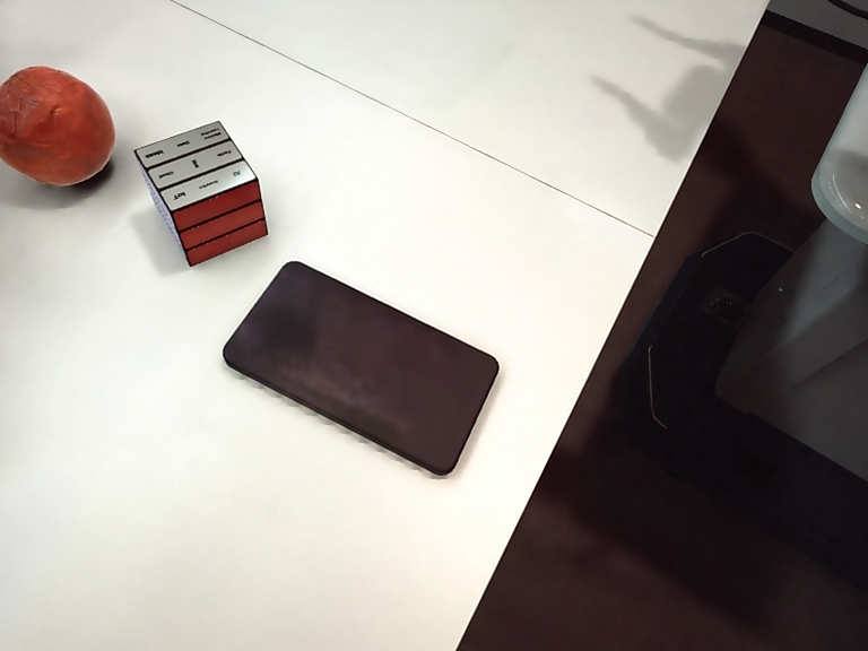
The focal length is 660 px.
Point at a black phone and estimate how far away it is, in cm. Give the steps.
Pixel: (383, 357)
Edges: (251, 308), (476, 421)
Apparent size = sqrt((476 - 251)^2 + (421 - 308)^2) = 252 px
Real size ≈ 15.9 cm
Depth = focal length * real size / apparent size = 660 * 15.9 / 252 = 41.6 cm
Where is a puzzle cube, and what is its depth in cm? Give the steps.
Pixel: (218, 200)
Edges: (181, 133), (230, 249)
Apparent size = sqrt((230 - 181)^2 + (249 - 133)^2) = 126 px
Real size ≈ 7.9 cm
Depth = focal length * real size / apparent size = 660 * 7.9 / 126 = 41.4 cm
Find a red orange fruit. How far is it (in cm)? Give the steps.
Pixel: (71, 118)
Edges: (57, 70), (57, 186)
Apparent size = 186 - 70 = 116 px
Real size ≈ 7.4 cm
Depth = focal length * real size / apparent size = 660 * 7.4 / 116 = 42.1 cm
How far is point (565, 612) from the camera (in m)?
1.075
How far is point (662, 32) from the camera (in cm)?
62.6
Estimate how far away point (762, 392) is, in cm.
105.0
